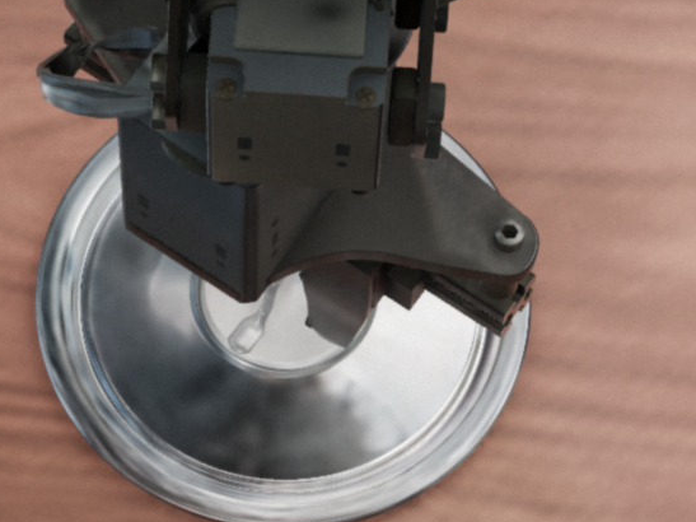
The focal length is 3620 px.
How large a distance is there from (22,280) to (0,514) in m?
0.05

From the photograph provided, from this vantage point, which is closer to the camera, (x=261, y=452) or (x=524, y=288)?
(x=524, y=288)

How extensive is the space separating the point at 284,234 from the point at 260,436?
9.9 cm

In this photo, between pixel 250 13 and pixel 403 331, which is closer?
pixel 250 13

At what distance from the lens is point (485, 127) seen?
0.75 meters

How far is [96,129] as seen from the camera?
75.1 centimetres

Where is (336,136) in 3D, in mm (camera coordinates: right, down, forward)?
(-2, -20, 578)

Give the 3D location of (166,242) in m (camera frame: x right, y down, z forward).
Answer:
(-0.032, -0.003, 0.638)

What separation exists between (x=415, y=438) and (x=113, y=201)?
3.17 inches

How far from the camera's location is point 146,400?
28.50 inches

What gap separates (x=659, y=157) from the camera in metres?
0.75

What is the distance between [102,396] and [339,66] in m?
0.17

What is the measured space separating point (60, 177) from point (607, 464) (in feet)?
0.42

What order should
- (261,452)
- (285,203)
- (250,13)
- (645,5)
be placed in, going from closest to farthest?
(250,13) → (285,203) → (261,452) → (645,5)

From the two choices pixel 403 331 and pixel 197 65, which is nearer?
pixel 197 65

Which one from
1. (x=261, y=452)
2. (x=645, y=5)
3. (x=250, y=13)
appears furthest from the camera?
(x=645, y=5)

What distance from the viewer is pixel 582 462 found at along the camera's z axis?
0.72 m

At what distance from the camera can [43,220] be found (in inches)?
29.21

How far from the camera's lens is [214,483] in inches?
28.33

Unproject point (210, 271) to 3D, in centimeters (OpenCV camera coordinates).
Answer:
(-2.4, 0.2, 63.7)

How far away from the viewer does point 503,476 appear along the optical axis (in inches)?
28.46

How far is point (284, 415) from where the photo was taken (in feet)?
2.37
